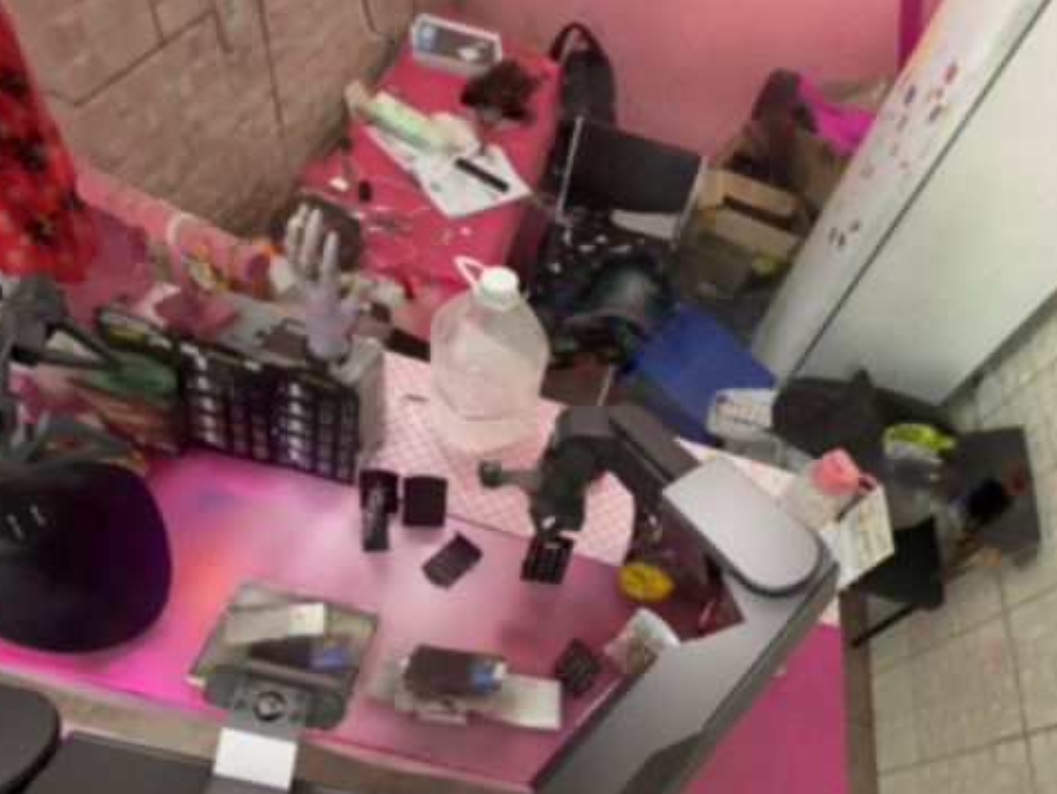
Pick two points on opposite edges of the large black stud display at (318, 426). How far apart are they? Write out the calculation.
True span ~ 11.7 cm
Edges: (276, 423), (358, 429)
Apparent span = sqrt((358 - 276)**2 + (429 - 423)**2) = 82 px
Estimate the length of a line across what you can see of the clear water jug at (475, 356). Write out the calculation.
True span ~ 17.1 cm
Edges: (430, 346), (544, 373)
Apparent span = sqrt((544 - 430)**2 + (373 - 346)**2) = 117 px
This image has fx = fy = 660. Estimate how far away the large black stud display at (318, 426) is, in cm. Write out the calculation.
Depth = focal length * true span / apparent span = 660 * 11.7 / 82 = 94.2 cm
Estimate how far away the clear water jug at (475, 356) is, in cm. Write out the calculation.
Depth = focal length * true span / apparent span = 660 * 17.1 / 117 = 96.5 cm
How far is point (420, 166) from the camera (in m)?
1.83
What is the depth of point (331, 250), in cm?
77.3
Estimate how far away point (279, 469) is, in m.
1.00
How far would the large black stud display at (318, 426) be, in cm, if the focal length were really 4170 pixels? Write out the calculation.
Depth = focal length * true span / apparent span = 4170 * 11.7 / 82 = 595.0 cm
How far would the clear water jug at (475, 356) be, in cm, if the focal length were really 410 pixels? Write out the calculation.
Depth = focal length * true span / apparent span = 410 * 17.1 / 117 = 59.9 cm
